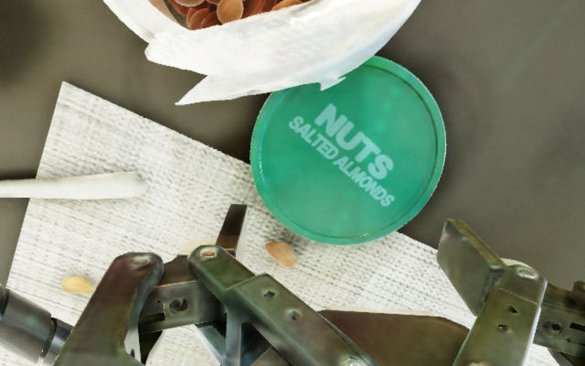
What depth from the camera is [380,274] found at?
0.191 meters

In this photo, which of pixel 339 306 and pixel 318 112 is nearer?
pixel 339 306

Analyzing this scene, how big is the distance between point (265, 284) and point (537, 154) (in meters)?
0.152

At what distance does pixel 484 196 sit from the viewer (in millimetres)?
180

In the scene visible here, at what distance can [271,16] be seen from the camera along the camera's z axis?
9.4 centimetres

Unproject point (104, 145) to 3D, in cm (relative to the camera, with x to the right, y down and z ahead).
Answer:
(-8.5, -1.7, 16.5)

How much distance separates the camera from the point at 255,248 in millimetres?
184

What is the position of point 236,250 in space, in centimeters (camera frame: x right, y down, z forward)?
(-1.9, 2.2, 12.0)

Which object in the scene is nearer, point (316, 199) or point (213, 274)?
point (213, 274)

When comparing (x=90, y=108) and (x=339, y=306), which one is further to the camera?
(x=90, y=108)

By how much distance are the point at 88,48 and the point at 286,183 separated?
0.101 m

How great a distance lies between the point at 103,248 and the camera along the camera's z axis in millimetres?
183

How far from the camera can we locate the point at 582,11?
152 millimetres

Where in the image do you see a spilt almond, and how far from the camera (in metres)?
(66,286), 0.183 metres

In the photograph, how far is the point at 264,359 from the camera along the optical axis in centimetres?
7.9

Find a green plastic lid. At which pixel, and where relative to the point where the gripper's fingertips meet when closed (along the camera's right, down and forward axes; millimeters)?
(388, 140), offset (21, -35, -10)

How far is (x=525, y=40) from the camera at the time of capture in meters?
0.155

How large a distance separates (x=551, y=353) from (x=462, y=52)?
0.387 feet

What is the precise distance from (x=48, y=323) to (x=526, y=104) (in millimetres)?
197
